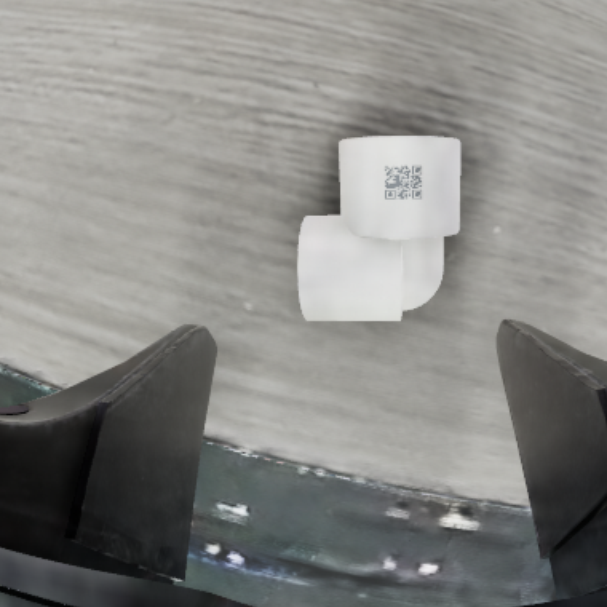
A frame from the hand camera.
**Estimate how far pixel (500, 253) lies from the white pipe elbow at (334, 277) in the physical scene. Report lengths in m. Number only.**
0.068

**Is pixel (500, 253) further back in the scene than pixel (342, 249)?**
Yes

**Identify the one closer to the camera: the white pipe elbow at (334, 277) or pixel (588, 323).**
white pipe elbow at (334, 277)

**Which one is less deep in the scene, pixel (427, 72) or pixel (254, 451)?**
pixel (427, 72)

